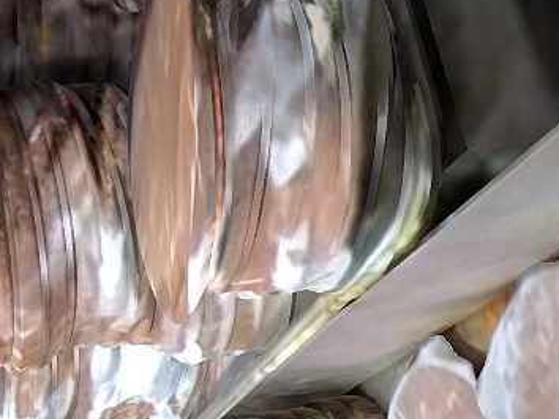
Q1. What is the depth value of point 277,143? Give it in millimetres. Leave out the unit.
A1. 275

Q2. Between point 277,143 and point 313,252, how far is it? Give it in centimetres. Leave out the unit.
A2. 3.8

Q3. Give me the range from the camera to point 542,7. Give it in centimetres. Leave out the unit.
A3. 32.1

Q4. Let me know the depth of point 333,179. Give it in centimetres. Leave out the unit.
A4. 27.9

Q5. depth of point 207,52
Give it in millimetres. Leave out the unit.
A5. 272

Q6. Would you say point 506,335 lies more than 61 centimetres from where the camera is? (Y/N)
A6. N.

